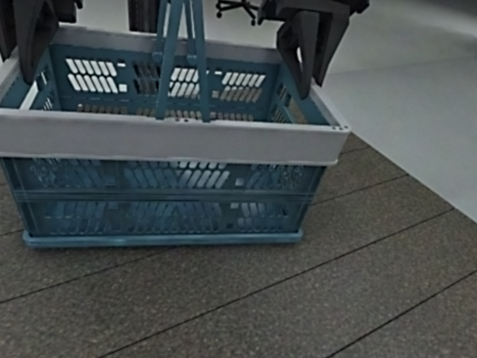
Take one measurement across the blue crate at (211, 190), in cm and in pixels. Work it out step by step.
Physical span ~ 36.2 cm
Edges: (25, 242), (273, 46)
Apparent span = sqrt((273 - 25)**2 + (242 - 46)**2) = 316 px
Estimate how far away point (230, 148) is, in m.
0.286
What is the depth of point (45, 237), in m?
0.338
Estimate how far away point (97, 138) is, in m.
0.262
